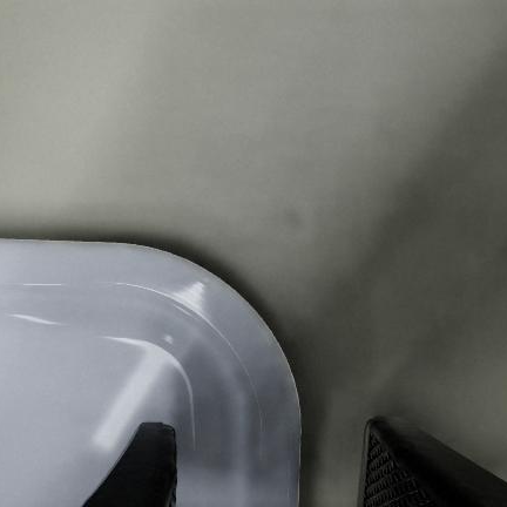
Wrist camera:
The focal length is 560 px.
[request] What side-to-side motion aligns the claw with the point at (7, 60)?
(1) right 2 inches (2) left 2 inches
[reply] (2) left 2 inches
